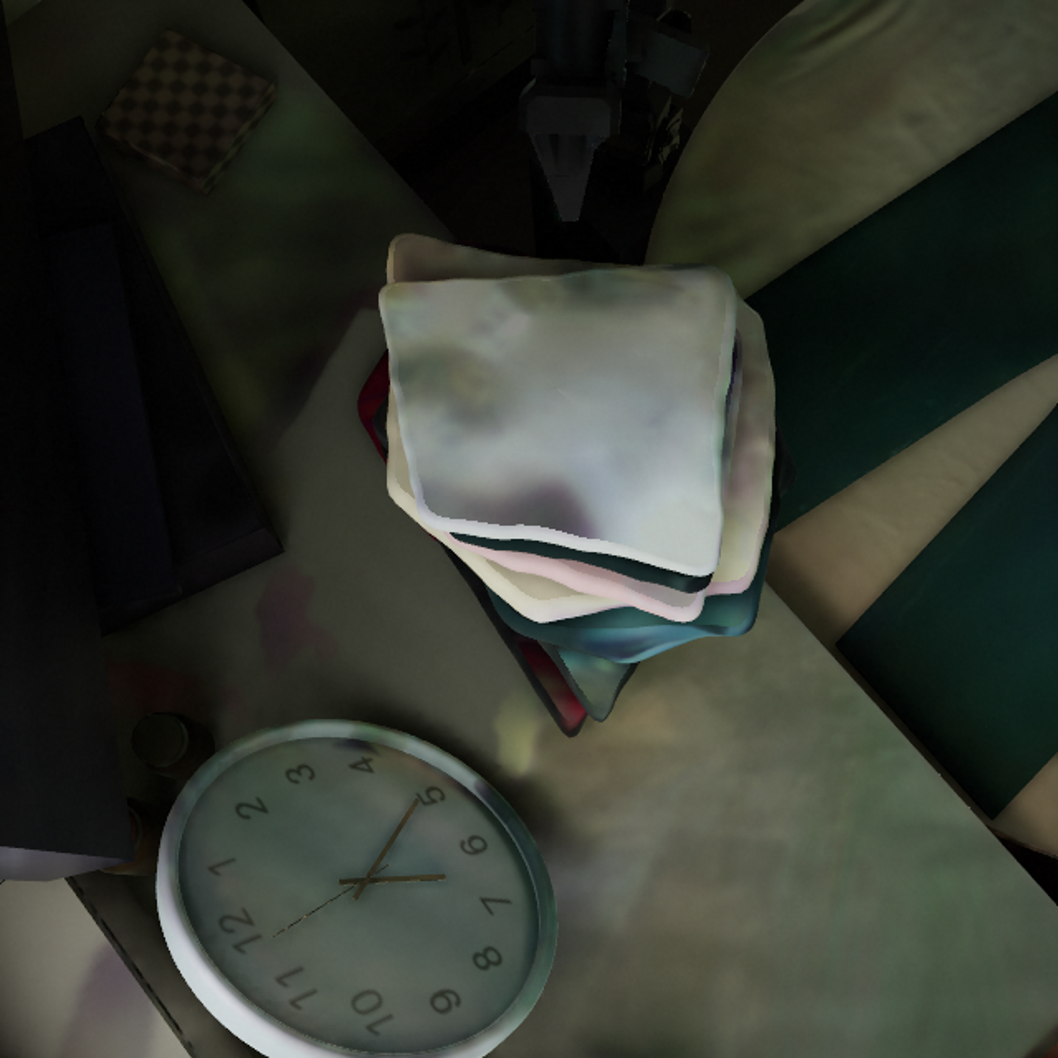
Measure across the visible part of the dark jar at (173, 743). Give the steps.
True span ≈ 5.1 cm
Opposite edges: (158, 773), (187, 716)
Span in pixels = sqrt((187 - 158)^2 + (773 - 716)^2) = 64 px
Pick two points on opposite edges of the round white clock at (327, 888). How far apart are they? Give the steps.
True span ≈ 31.1 cm
Opposite edges: (157, 888), (553, 888)
Span in pixels = 553 - 157 = 396 px
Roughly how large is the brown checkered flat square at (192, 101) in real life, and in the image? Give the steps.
True span ≈ 12.8 cm
Opposite edges: (148, 165), (224, 56)
Span in pixels = sqrt((224 - 148)^2 + (165 - 56)^2) = 133 px
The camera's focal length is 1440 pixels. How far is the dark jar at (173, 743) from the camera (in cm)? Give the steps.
Depth = focal length * true span / span in pixels = 1440 * 5.1 / 64 = 114.7 cm
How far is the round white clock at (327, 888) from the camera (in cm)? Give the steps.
Depth = focal length * true span / span in pixels = 1440 * 31.1 / 396 = 113.1 cm
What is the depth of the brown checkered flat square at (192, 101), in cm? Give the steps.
Depth = focal length * true span / span in pixels = 1440 * 12.8 / 133 = 138.6 cm
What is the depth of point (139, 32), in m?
1.43
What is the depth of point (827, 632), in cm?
129.8
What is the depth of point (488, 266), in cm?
111.4
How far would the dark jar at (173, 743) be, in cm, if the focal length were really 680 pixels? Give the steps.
Depth = focal length * true span / span in pixels = 680 * 5.1 / 64 = 54.2 cm
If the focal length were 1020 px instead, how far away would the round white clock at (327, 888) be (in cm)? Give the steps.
Depth = focal length * true span / span in pixels = 1020 * 31.1 / 396 = 80.1 cm
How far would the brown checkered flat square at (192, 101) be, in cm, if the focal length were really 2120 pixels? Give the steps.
Depth = focal length * true span / span in pixels = 2120 * 12.8 / 133 = 204.0 cm
